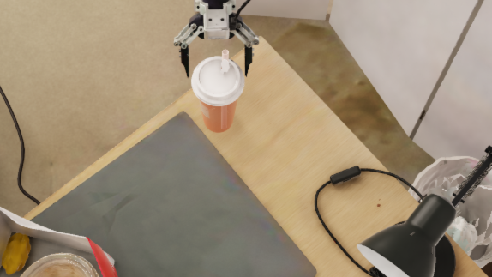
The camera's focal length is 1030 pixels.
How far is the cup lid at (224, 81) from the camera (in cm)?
178.8
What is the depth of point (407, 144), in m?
2.725
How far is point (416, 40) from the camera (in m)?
2.372
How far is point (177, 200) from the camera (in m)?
1.897
